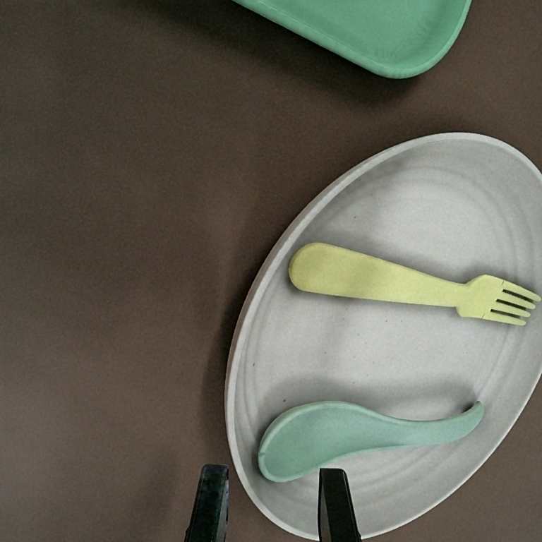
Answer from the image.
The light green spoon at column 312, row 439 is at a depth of two hundred seven millimetres.
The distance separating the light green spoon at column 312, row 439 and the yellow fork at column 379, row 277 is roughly eighty-five millimetres.
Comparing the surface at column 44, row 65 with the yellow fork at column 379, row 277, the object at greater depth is the yellow fork at column 379, row 277.
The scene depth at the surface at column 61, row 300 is one hundred forty-seven millimetres.
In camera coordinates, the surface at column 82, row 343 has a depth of one hundred fifty-five millimetres.
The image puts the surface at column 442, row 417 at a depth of two hundred fifty-six millimetres.
